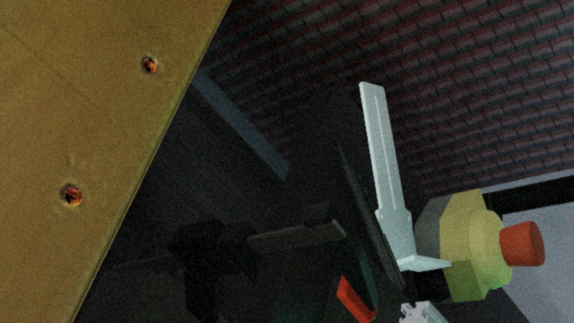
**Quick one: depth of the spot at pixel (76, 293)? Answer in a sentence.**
The distance from the camera to the spot at pixel (76, 293) is 225 millimetres.

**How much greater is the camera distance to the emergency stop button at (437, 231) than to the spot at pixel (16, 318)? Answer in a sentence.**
With the spot at pixel (16, 318) set to zero depth, the emergency stop button at (437, 231) sits at 322 millimetres.

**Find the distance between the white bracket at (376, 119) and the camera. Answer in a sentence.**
Along the camera's viewing axis, the white bracket at (376, 119) is 526 millimetres out.

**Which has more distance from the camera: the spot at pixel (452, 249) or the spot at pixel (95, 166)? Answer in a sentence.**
In terms of distance to the camera, between the spot at pixel (95, 166) and the spot at pixel (452, 249) the larger belongs to the spot at pixel (452, 249).

